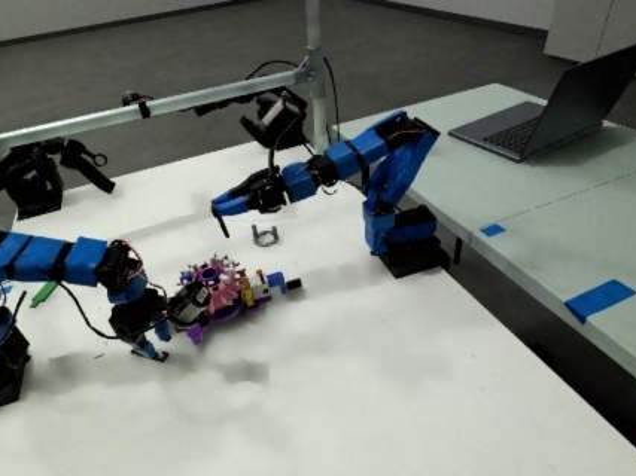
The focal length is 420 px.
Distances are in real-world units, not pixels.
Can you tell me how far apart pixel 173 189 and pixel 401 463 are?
80.7 centimetres

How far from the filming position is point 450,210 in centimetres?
86.9

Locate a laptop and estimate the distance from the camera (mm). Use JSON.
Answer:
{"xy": [580, 115], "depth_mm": 996}

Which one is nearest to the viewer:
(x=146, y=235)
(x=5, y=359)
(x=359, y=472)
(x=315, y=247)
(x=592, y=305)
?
(x=359, y=472)

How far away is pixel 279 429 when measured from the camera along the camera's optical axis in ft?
1.72

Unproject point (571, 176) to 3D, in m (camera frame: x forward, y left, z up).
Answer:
(0.935, -0.542, 0.133)

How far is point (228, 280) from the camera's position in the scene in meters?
0.61

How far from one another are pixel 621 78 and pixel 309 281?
854 mm

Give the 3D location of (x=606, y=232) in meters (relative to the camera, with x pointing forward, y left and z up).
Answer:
(0.776, -0.512, 0.009)

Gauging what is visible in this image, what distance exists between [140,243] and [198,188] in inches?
8.92

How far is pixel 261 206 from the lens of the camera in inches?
22.97

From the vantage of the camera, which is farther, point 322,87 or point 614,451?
point 322,87

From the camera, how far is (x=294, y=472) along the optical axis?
48.1cm

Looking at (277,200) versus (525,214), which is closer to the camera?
(277,200)

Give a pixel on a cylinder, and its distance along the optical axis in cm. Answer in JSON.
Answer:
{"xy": [225, 289], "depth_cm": 62.3}

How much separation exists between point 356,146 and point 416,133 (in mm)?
84

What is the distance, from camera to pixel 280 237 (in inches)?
33.11

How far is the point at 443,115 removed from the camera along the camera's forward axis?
1.26m

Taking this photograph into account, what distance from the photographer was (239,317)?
67.7 centimetres
